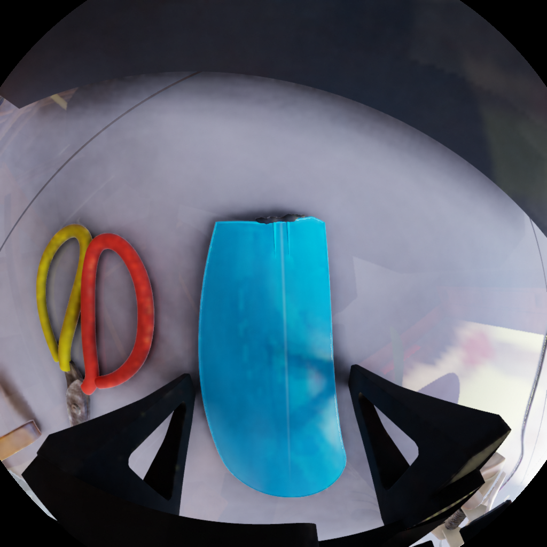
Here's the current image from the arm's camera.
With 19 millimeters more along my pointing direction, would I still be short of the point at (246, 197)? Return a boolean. true
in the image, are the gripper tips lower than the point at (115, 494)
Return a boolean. false
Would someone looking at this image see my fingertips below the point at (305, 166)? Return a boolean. true
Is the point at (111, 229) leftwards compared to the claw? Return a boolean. true
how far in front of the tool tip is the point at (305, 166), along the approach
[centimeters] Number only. 3.6
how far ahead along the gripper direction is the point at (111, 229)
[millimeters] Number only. 28
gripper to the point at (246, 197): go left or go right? left
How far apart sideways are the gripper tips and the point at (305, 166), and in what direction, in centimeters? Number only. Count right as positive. 1.9
